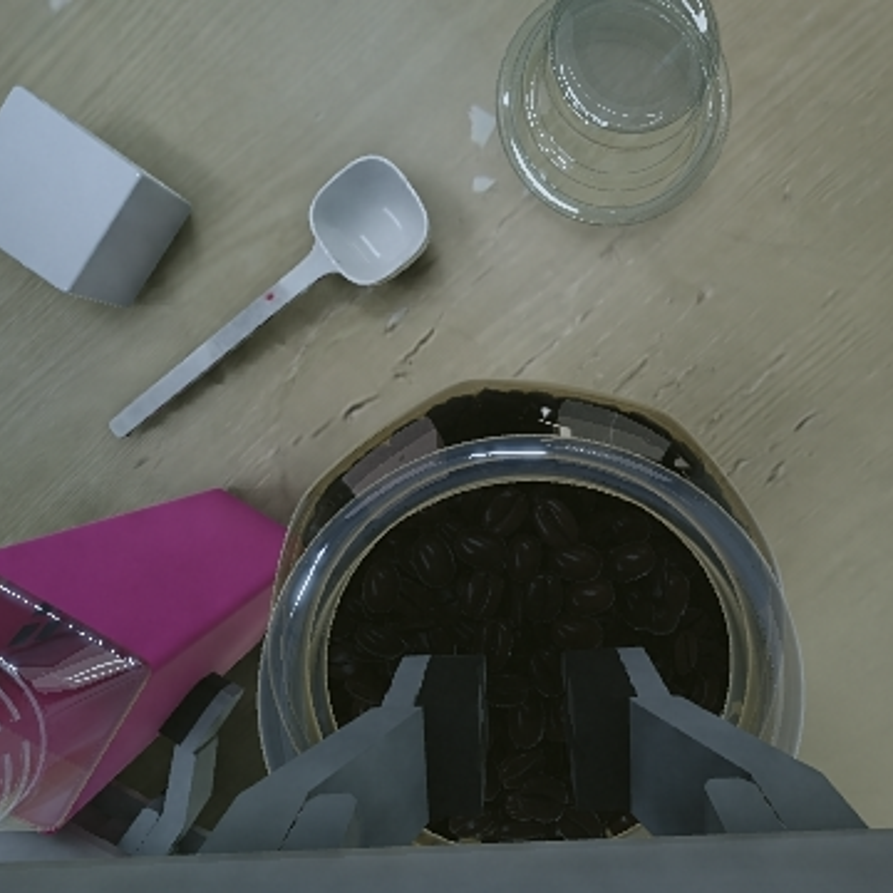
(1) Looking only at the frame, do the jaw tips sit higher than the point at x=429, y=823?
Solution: Yes.
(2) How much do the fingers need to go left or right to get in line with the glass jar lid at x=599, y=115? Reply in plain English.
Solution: 3 centimetres to the right, approximately.
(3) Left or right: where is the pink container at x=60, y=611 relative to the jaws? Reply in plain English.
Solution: The answer is left.
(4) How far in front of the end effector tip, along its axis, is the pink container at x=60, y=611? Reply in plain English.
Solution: Roughly 3 centimetres.
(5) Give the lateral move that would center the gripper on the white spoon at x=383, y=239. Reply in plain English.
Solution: Looks like 6 centimetres to the left.
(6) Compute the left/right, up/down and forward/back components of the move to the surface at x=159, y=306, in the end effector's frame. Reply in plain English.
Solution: The TCP reaches the surface at x=159, y=306 after a tool-frame translation of 16 centimetres to the left, 10 centimetres up and 13 centimetres forward.
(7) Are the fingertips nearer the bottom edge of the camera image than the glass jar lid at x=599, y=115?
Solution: Yes.
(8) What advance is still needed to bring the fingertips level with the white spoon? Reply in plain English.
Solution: 13 centimetres from the fingertips.
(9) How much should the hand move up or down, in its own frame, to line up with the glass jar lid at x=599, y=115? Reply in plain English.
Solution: The up/down offset of the glass jar lid at x=599, y=115 from the tool axis, in the tool frame, is 15 centimetres up.
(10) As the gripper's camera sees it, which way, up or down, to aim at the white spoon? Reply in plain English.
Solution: Direction: up.
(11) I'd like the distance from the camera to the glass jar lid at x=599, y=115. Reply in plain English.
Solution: Approximately 16 centimetres.
